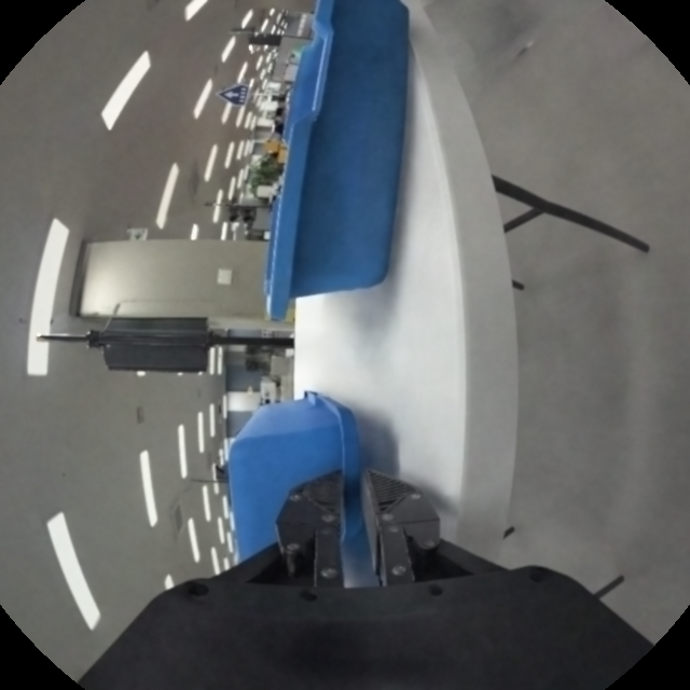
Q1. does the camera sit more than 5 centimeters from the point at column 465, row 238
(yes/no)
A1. yes

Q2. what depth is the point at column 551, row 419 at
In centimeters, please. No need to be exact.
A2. 75

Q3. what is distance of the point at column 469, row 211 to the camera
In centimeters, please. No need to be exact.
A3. 13

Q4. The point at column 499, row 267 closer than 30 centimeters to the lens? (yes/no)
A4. yes

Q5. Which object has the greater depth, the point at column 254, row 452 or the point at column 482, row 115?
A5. point at column 482, row 115

